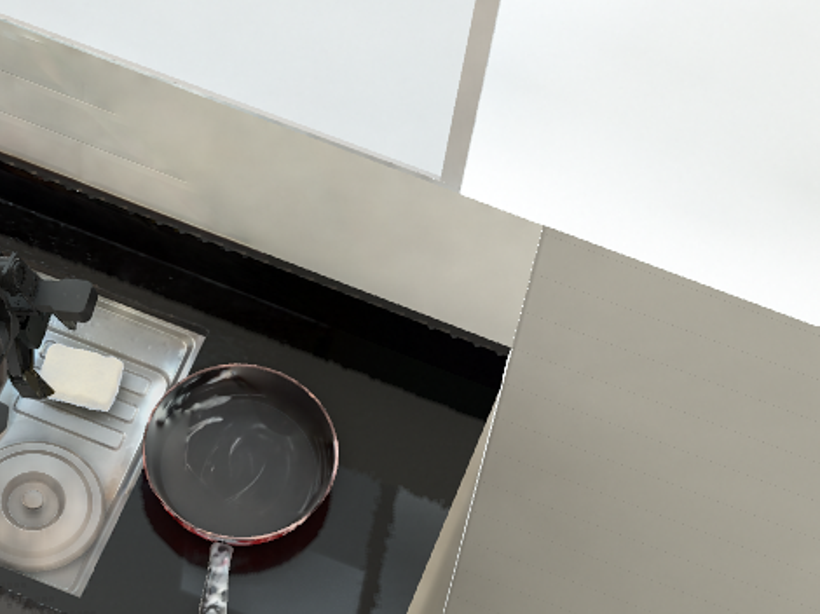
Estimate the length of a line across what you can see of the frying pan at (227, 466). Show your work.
Physical size ≈ 24.3 cm
Opposite edges: (165, 510), (338, 443)
Size in pixels = √((338 − 165)² + (510 − 443)²) = 186 px
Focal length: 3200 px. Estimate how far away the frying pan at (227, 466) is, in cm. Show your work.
Depth = focal length × physical size ÷ size in pixels = 3200 × 24.3 ÷ 186 = 418.1 cm
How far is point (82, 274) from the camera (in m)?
4.363
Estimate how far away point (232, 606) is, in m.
4.131
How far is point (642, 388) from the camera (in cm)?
418.4
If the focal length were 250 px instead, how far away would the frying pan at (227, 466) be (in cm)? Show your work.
Depth = focal length × physical size ÷ size in pixels = 250 × 24.3 ÷ 186 = 32.7 cm
